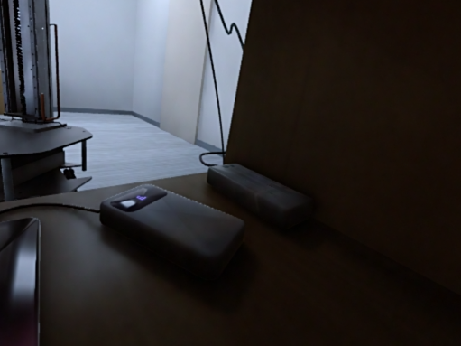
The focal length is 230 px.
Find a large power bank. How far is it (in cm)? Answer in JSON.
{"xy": [235, 178], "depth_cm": 32.0}
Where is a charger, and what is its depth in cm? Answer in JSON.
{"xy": [191, 234], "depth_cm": 19.2}
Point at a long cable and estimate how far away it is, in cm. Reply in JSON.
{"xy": [232, 25], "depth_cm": 41.4}
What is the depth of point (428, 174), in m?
0.210
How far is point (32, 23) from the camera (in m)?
0.826
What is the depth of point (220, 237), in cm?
19.4
